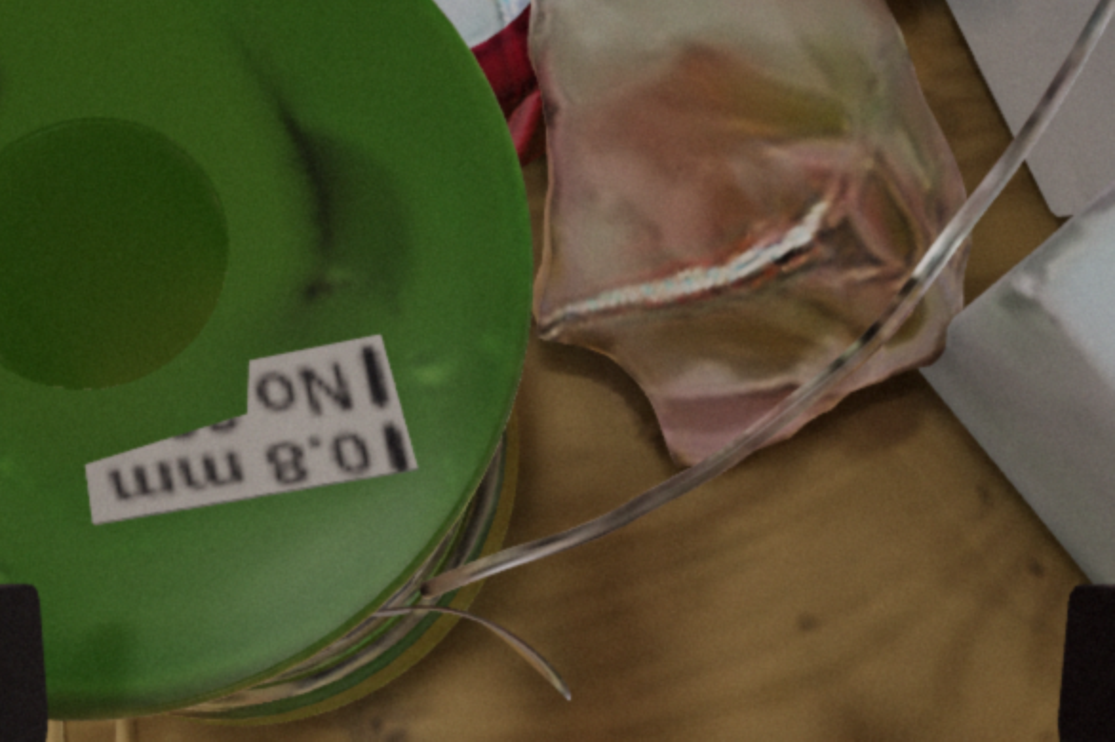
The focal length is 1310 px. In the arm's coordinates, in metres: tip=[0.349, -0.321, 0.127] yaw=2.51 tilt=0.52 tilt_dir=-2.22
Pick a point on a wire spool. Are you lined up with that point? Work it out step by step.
Wire spool: pixel (118, 423)
Spot straight below the gripper: (519, 694)
Offset right in the image ≈ -0.045 m
Offset up in the image ≈ 0.026 m
Image right, in the arm's axes = (cos(yaw), sin(yaw)) = (cos(2.51), sin(2.51)) = (-0.807, 0.590)
Image up, in the arm's axes = (-sin(yaw), cos(yaw)) = (-0.590, -0.807)
Move = offset right · image right + offset up · image up = -0.045 · (-0.807, 0.590) + 0.026 · (-0.590, -0.807) = (0.021, -0.048) m
Goal = tip + move = (0.349, -0.321) + (0.021, -0.048) = (0.370, -0.369) m
Length of the move = √(0.021² + (-0.048)²) = 0.052 m
Lined up (within 0.02 m)? 0.052 ≥ 0.02, so no
